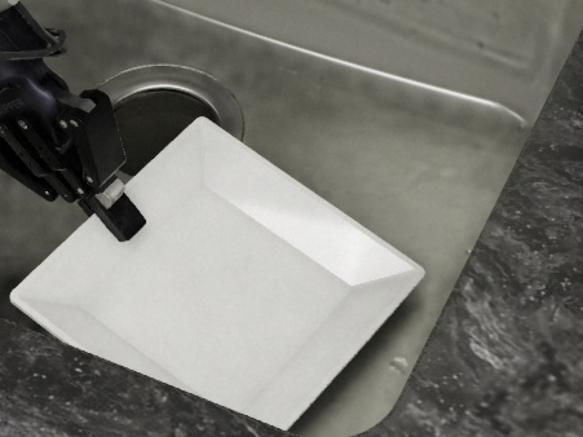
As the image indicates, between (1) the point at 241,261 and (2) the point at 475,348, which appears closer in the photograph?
(2) the point at 475,348

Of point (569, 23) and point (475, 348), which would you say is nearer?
point (475, 348)

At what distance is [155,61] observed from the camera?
50.86 inches

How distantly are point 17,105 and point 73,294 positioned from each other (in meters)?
0.12

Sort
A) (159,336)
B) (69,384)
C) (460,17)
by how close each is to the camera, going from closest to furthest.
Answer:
1. (69,384)
2. (159,336)
3. (460,17)

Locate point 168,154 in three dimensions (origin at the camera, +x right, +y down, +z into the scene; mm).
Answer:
(-80, -41, 1167)

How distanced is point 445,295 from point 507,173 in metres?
0.11

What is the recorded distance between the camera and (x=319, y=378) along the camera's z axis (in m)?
1.10

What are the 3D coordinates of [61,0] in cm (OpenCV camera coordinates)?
(-16.9, -16.0, 132.3)

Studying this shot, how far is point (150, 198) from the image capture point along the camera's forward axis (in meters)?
1.16

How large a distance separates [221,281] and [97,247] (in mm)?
81

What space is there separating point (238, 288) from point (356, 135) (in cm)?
16.9

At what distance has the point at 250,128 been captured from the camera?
1.25 m

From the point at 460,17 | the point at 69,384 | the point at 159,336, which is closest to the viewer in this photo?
the point at 69,384

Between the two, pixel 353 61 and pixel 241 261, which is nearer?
pixel 241 261

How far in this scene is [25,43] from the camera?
1.08 metres

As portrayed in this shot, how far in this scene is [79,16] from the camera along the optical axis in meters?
1.31

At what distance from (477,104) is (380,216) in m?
0.12

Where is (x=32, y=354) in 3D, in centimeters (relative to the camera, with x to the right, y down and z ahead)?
(-13.7, 7.2, 95.6)

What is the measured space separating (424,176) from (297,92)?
0.381 ft

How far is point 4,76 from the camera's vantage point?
3.519ft

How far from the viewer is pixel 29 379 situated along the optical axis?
94.7 centimetres

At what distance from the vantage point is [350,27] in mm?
1259
